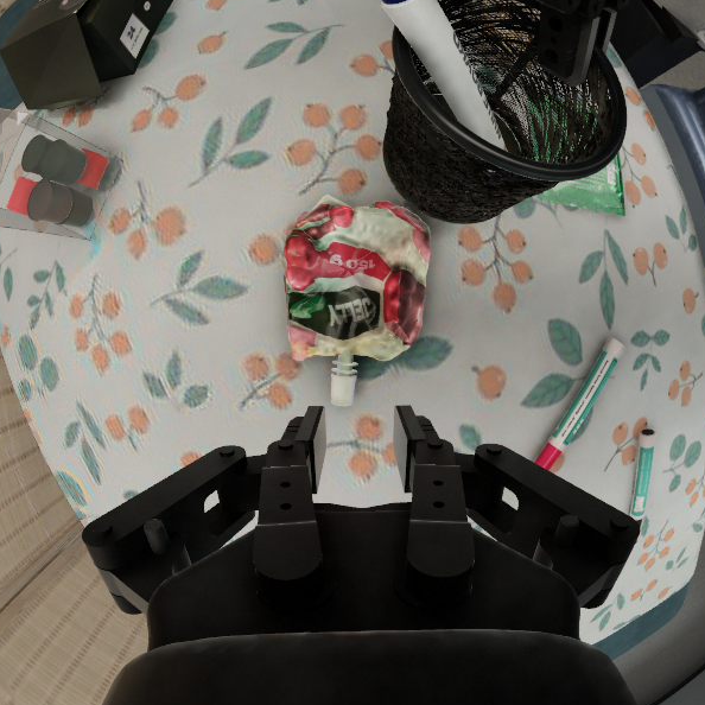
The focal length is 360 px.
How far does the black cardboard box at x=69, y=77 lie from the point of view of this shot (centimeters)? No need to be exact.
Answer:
~17 cm
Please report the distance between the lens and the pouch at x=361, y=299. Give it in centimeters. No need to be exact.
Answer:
~22 cm
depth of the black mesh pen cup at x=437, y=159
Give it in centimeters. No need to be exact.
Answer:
~11 cm
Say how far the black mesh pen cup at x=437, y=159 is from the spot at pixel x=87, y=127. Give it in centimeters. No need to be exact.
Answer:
~33 cm
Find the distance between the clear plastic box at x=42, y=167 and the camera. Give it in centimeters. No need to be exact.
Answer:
~15 cm
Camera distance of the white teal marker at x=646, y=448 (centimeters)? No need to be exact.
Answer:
~25 cm
